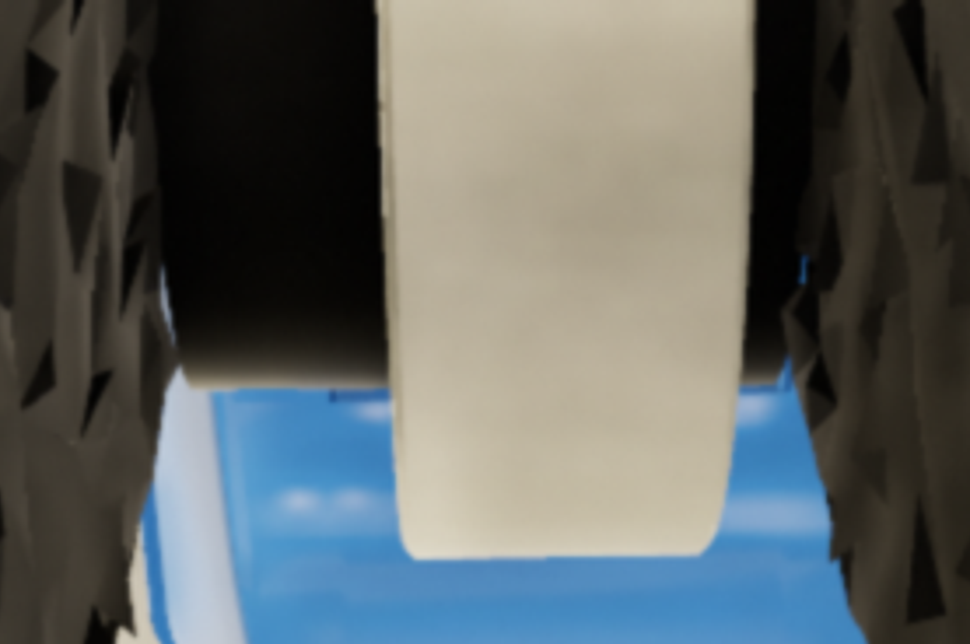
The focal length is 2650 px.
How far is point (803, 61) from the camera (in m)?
0.09
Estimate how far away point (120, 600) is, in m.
0.08
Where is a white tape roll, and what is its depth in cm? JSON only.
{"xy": [516, 145], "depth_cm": 8.2}
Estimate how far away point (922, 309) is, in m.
0.07
